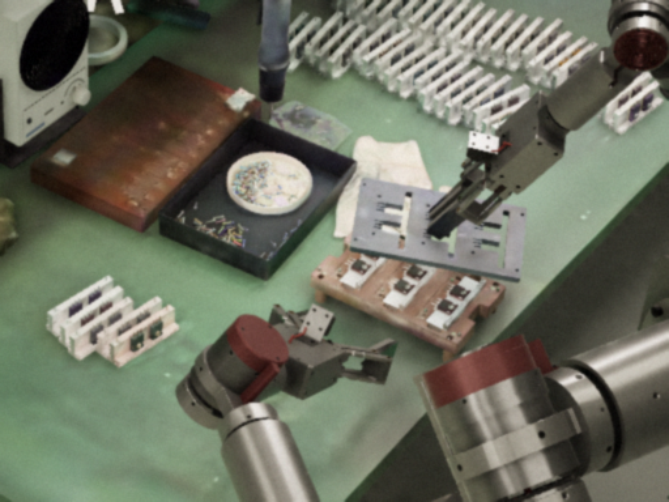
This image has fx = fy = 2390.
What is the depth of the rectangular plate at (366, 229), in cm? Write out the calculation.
True span ≈ 19.9 cm
Edge pixels: (355, 213), (523, 245)
Span in pixels = √((523 − 355)² + (245 − 213)²) = 171 px
Distance = focal length × true span / span in pixels = 2390 × 19.9 / 171 = 278.1 cm
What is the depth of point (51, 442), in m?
2.625
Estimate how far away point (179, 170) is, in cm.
293.7
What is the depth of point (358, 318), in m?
2.801
